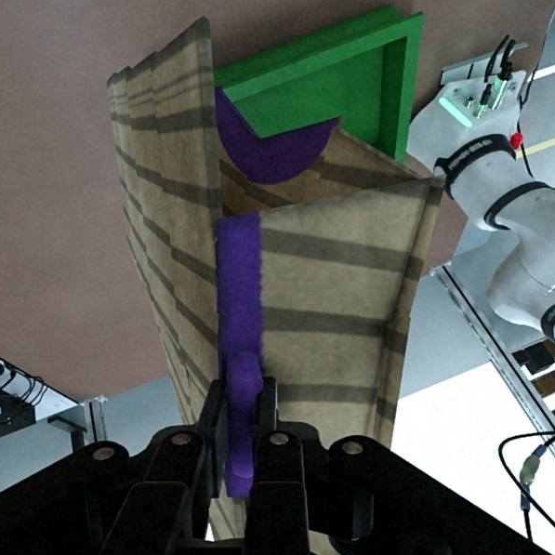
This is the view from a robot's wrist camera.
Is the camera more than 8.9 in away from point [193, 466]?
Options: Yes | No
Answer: No
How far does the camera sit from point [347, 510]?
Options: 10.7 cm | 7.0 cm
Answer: 10.7 cm
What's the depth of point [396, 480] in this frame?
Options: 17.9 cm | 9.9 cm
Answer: 9.9 cm
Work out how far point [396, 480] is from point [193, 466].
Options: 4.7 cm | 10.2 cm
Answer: 4.7 cm
